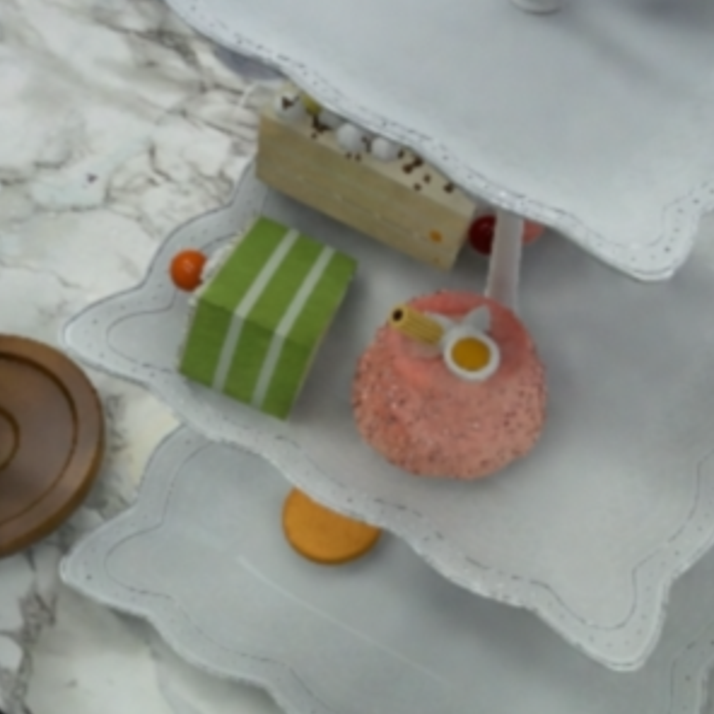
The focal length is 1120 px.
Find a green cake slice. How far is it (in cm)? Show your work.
Position in the image: (285, 273)
Edge pixels: (169, 271), (323, 342)
Size in the image = √((323 - 169)² + (342 - 271)²) = 170 px
Actual size ≈ 5.1 cm
Depth = focal length · actual size / size in the image = 1120 · 5.1 / 170 = 33.6 cm
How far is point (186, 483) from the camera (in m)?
0.462
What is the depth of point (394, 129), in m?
0.222
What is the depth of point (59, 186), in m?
0.558
